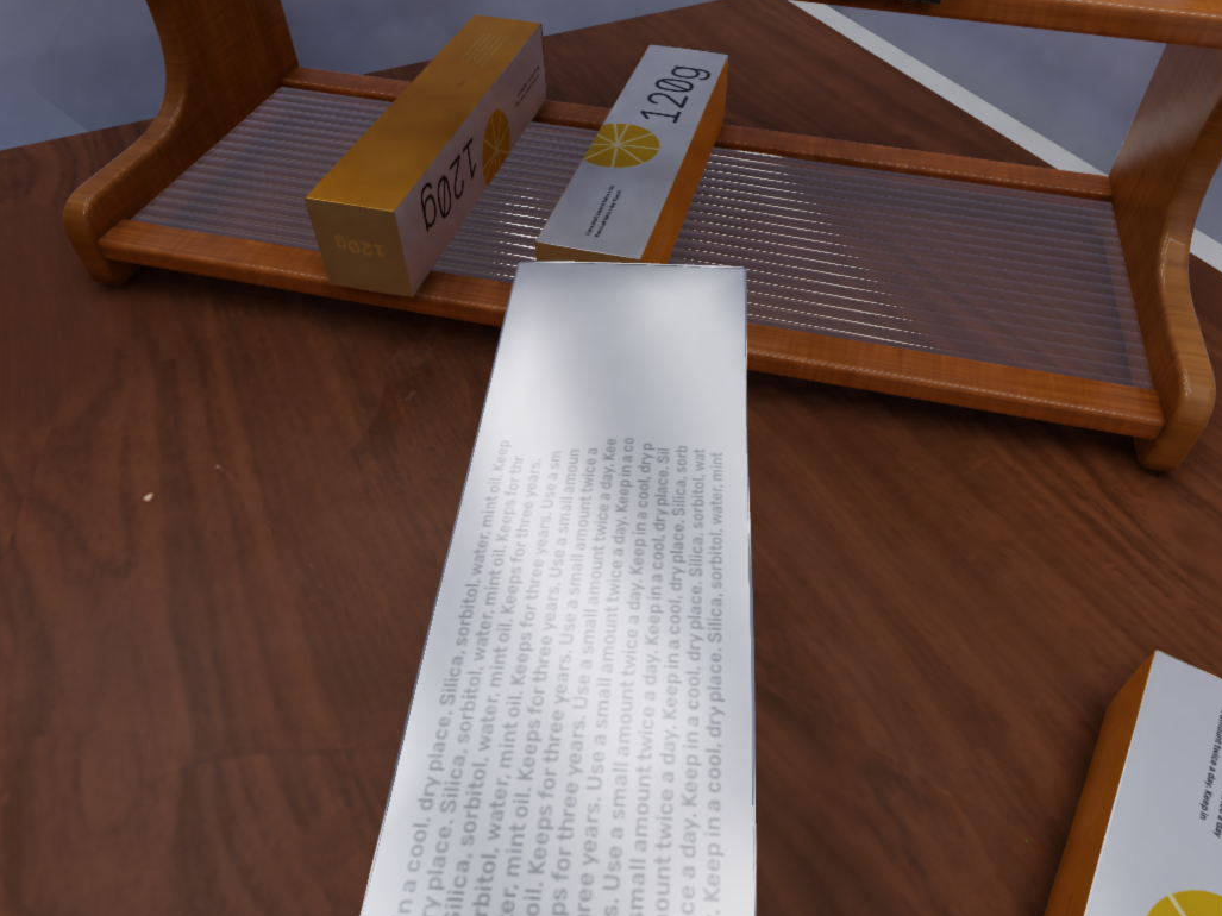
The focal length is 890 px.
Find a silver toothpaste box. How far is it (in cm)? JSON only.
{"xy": [551, 784], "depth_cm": 10.2}
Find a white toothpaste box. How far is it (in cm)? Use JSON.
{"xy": [670, 117], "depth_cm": 41.8}
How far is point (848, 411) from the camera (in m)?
0.38
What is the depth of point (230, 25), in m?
0.47
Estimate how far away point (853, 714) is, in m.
0.29
